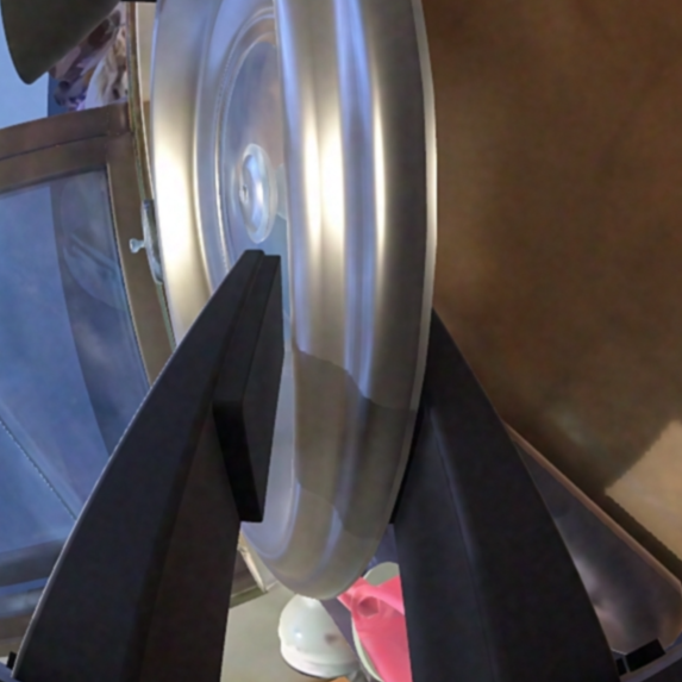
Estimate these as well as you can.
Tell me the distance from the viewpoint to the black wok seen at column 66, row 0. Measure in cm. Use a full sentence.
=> The camera is separated from the black wok seen at column 66, row 0 by 13.8 cm.
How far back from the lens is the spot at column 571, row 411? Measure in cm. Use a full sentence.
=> The depth of the spot at column 571, row 411 is 9.9 cm.
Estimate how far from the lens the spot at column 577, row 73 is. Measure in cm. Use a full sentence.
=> Seen from the camera, the spot at column 577, row 73 lies at a depth of 6.8 cm.
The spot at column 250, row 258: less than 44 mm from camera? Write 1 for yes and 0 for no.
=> 0
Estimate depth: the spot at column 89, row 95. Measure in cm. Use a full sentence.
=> Measured from the camera, the spot at column 89, row 95 is 60.1 cm away.
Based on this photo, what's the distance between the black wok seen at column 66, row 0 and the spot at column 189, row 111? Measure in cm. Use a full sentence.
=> The 3D distance between the black wok seen at column 66, row 0 and the spot at column 189, row 111 comes to 13.2 cm.
